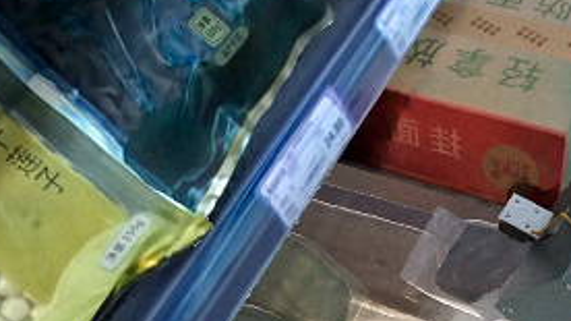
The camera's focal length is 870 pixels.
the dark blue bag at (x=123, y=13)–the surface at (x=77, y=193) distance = 10.1 cm
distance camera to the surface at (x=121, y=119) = 49.3 cm
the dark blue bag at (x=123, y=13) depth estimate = 48.9 cm
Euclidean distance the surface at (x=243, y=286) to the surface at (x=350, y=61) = 18.1 cm
